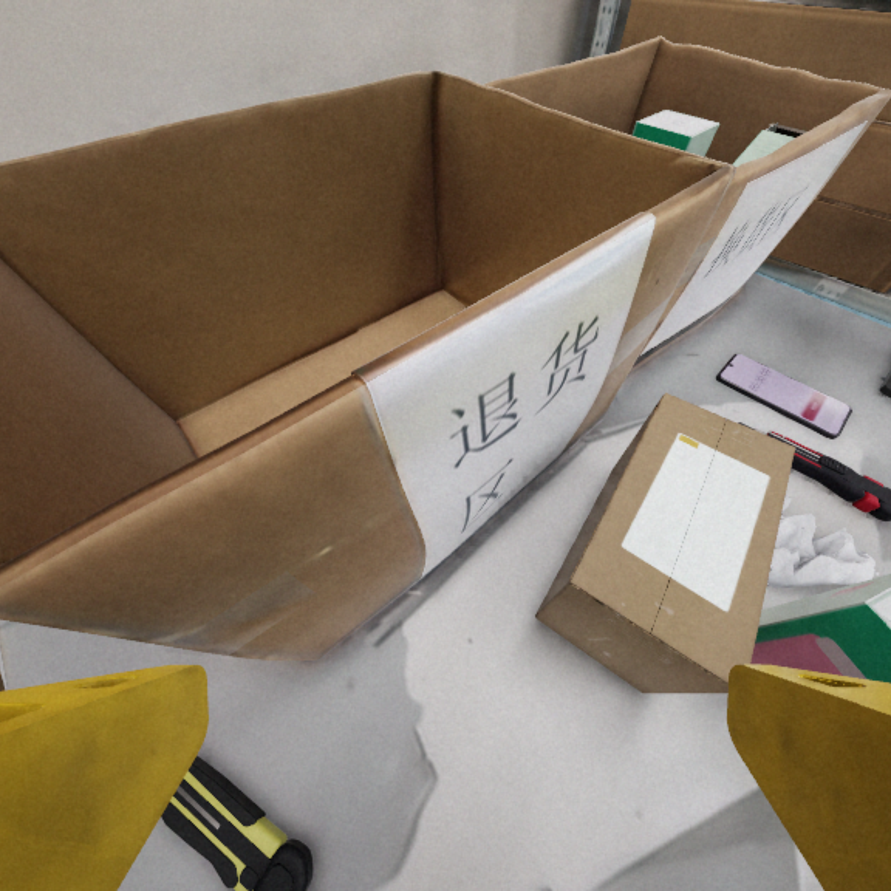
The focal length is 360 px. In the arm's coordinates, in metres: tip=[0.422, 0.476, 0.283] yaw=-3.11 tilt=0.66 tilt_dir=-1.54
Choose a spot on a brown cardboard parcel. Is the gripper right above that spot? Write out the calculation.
Brown cardboard parcel: at (696, 554)
Going straight down, the gripper lands at: (461, 695)
Error right in the image ~ 0.167 m
Error up in the image ~ 0.082 m
Image right, in the arm's axes = (cos(yaw), sin(yaw)) = (cos(-3.11), sin(-3.11)) = (-1.000, -0.032)
Image up, in the arm's axes = (-sin(yaw), cos(yaw)) = (0.032, -1.000)
Move = error right * image right + error up * image up = 0.167 * (-1.000, -0.032) + 0.082 * (0.032, -1.000) = (-0.164, -0.087) m
New position = tip + move = (0.422, 0.476) + (-0.164, -0.087) = (0.258, 0.389) m
Distance to move = sqrt((-0.164)**2 + (-0.087)**2) = 0.186 m
Lined up (within 0.02 m)? 0.186 >= 0.02, so no
